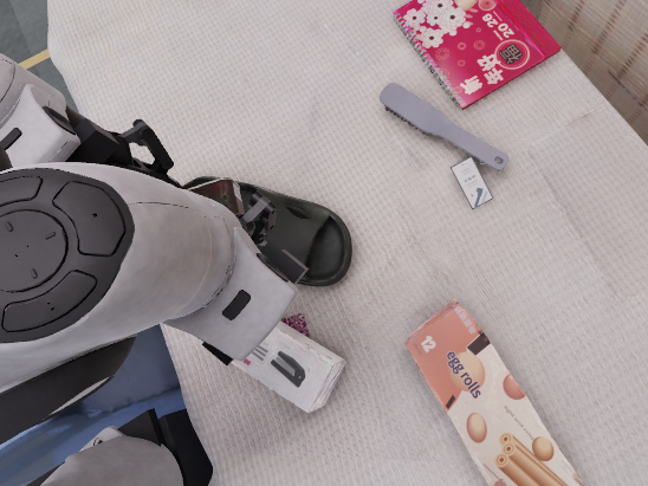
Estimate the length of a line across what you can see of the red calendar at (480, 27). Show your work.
Actual size ≈ 18.2 cm
Edges: (428, 65), (520, 0)
Apparent size = √((520 − 428)² + (65 − 0)²) = 113 px
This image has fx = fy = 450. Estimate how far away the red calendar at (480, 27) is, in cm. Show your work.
Distance from the camera = focal length × actual size / apparent size = 450 × 18.2 / 113 = 72.5 cm
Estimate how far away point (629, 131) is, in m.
0.631
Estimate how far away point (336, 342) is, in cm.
59.5
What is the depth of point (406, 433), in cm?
55.1
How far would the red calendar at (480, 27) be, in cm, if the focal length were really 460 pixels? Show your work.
Distance from the camera = focal length × actual size / apparent size = 460 × 18.2 / 113 = 74.1 cm
